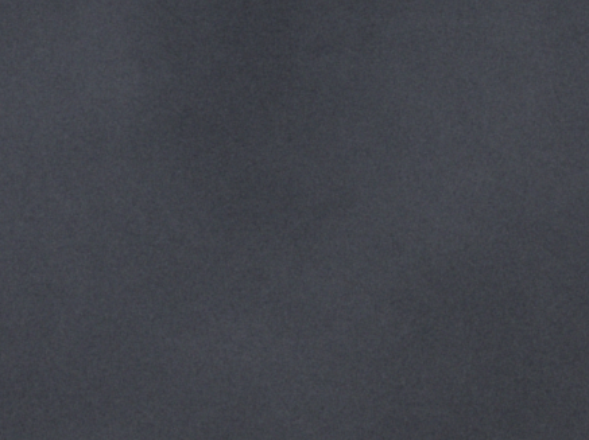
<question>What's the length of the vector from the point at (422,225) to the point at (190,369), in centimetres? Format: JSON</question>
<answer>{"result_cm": 3.3}</answer>
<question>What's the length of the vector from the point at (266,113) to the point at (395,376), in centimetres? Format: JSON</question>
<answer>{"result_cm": 3.6}</answer>
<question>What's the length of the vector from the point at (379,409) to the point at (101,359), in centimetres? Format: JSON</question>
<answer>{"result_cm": 3.4}</answer>
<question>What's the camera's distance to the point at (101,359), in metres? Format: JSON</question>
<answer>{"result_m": 0.135}</answer>
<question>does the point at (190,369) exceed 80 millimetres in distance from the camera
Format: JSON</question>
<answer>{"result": true}</answer>
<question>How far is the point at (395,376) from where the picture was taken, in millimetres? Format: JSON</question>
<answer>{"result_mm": 134}</answer>
